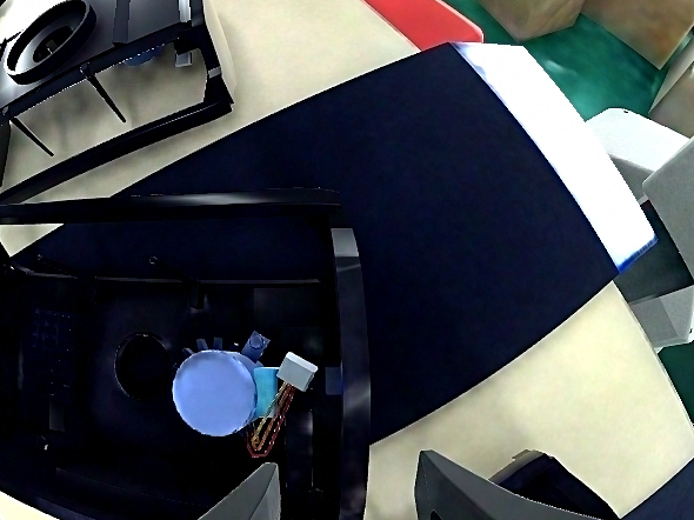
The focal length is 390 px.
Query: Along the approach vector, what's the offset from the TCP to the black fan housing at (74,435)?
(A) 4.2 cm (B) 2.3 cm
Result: A
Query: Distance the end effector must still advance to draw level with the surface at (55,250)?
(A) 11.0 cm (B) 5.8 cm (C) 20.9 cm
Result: A
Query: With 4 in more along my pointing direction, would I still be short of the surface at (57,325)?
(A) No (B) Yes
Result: A
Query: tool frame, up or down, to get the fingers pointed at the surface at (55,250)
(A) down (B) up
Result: B
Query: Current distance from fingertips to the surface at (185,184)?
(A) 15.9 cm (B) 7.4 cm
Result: A
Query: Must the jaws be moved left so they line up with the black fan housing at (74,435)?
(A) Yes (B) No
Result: A
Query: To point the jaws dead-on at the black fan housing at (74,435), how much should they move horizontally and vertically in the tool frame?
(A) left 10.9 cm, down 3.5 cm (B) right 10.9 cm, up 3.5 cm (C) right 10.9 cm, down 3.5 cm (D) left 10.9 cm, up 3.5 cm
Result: A
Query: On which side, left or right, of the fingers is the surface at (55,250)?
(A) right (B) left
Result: B
